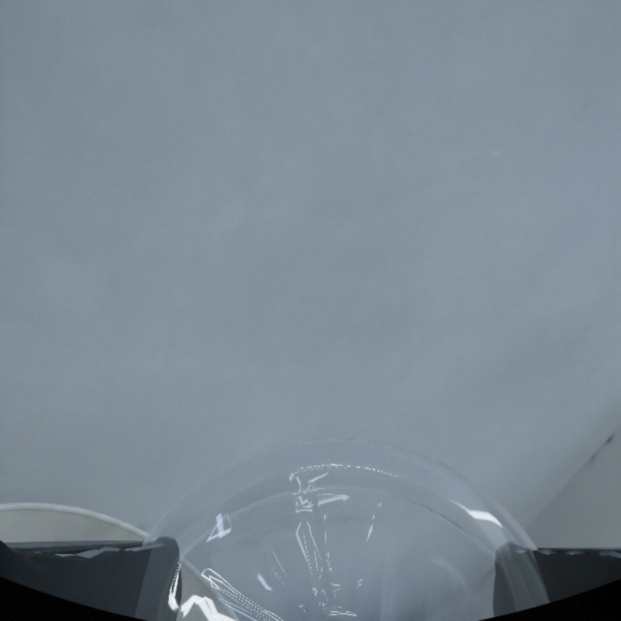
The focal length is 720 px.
The camera is separated from the spot at (3, 527) by 0.339 m.
The spot at (129, 602) and the spot at (127, 535) sit about 0.295 m from each other.
The spot at (128, 555) lies at roughly 0.088 m from the camera.
In camera coordinates, the spot at (129, 602) has a depth of 0.089 m.
The camera is separated from the spot at (127, 535) by 0.365 m.
Measured point to point, the spot at (3, 527) and the spot at (132, 582) are 0.286 m apart.
The depth of the spot at (34, 518) is 0.346 m.
The depth of the spot at (132, 582) is 0.090 m.
